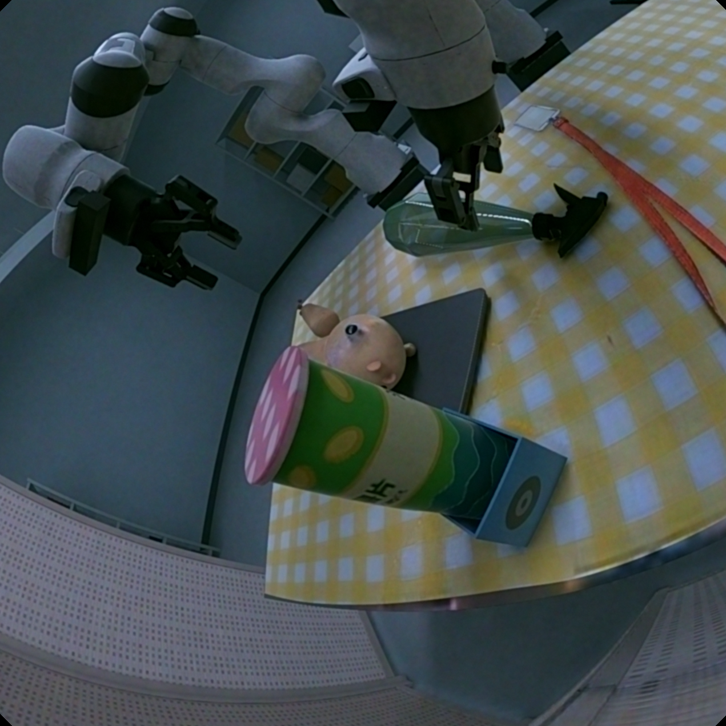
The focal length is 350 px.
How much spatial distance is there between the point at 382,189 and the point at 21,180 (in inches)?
29.34

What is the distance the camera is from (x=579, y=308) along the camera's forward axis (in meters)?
0.27

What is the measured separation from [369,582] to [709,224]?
0.48 metres

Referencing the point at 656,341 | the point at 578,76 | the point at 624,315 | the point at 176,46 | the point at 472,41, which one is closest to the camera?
the point at 472,41

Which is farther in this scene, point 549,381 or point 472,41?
point 549,381

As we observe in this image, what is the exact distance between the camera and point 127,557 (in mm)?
743

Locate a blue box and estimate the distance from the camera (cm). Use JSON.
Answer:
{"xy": [530, 475], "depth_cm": 19.8}

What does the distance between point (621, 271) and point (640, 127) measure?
22.4 cm

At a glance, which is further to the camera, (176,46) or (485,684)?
(485,684)

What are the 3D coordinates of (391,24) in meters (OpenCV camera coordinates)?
(0.017, -0.198, 0.135)

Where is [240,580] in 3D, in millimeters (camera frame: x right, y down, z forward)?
(-402, 716, 943)

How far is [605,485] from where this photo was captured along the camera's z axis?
19.3 centimetres

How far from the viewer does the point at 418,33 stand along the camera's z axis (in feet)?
0.45

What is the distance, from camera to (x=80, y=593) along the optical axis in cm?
53.7

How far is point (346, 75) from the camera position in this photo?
20.8cm

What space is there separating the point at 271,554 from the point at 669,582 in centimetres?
88.3

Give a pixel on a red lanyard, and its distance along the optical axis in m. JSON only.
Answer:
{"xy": [544, 116], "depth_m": 0.407}

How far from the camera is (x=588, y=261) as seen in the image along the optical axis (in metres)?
0.28

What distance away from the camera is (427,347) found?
0.40 m
